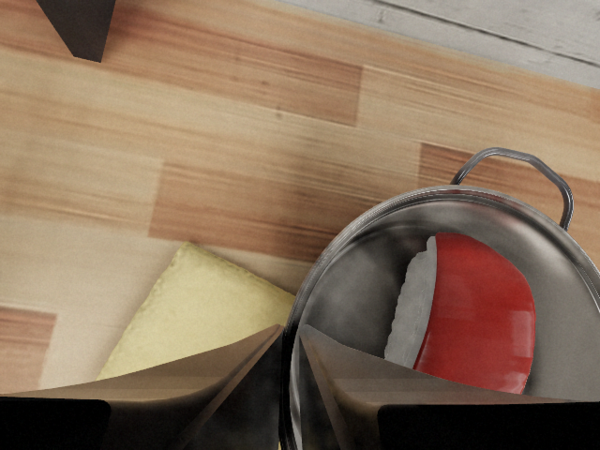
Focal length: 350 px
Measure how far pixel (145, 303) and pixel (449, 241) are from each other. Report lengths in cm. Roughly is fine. Roughly 10 centimetres
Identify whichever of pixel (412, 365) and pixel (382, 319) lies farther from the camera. Pixel (382, 319)
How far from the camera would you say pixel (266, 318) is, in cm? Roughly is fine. Roughly 13 centimetres
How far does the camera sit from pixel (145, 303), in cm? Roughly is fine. Roughly 12 centimetres
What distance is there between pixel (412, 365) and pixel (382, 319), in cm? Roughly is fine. Roughly 3 centimetres
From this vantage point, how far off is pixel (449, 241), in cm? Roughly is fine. Roughly 10 centimetres
